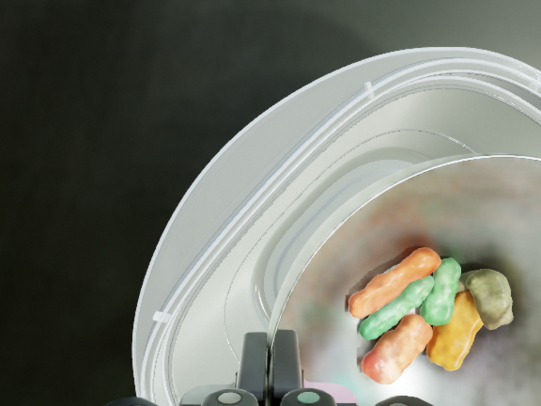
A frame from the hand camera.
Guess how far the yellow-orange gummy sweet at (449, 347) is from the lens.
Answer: 21.4 centimeters
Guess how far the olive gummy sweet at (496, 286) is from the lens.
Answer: 20.7 centimeters
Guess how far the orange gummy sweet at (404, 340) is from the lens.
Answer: 21.4 centimeters
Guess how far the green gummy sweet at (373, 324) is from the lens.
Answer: 21.1 centimeters
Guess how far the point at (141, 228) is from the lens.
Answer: 24.8 centimeters
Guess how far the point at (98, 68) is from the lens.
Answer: 23.6 centimeters
